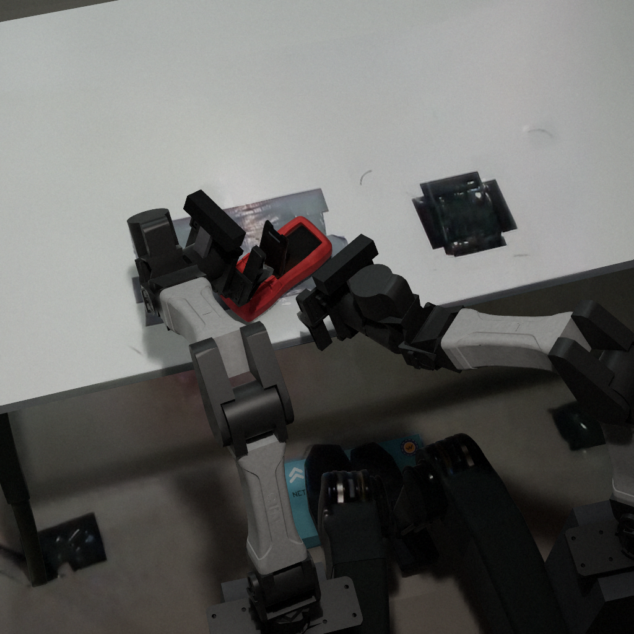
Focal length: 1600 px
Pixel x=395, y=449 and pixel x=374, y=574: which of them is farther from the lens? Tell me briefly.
Pixel x=395, y=449.
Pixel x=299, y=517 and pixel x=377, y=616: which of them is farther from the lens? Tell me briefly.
Pixel x=299, y=517.
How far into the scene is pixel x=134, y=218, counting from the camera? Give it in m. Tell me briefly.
Around 2.10 meters.
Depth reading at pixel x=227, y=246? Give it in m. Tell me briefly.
About 2.09 meters.
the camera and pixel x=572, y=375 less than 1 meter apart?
No
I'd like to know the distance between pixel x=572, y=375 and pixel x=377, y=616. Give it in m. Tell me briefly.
I get 0.65 meters.
